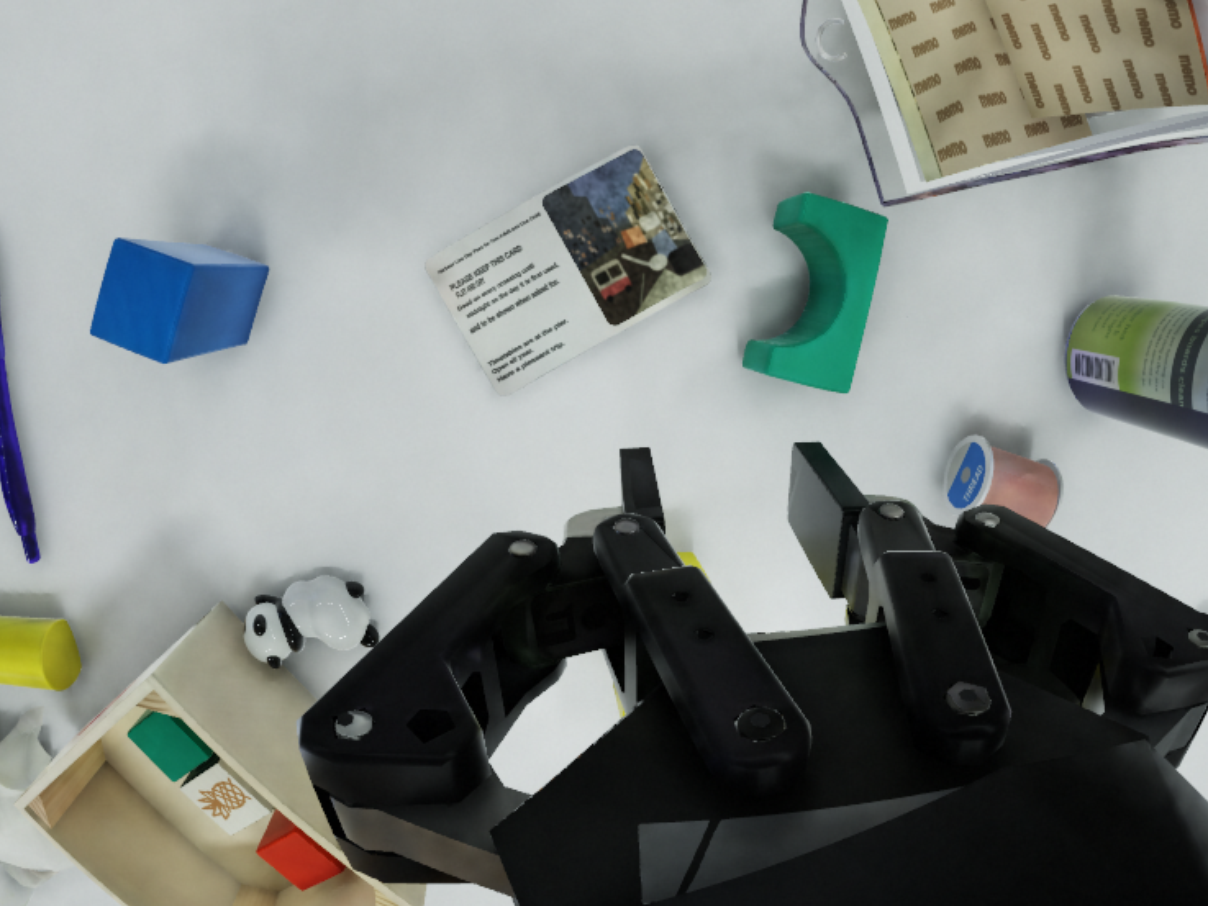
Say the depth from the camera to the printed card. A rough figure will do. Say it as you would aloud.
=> twenty-four centimetres
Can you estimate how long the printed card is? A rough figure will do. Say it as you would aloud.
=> eight centimetres
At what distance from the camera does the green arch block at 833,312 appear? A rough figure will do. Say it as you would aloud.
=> twenty-two centimetres
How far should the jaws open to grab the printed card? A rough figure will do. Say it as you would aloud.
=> five centimetres
